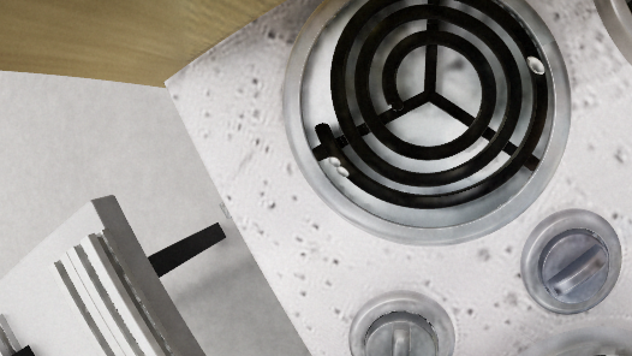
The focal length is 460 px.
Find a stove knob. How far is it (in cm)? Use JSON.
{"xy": [410, 340], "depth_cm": 21.8}
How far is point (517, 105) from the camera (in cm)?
18.5
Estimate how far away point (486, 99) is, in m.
0.186
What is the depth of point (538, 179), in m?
0.199
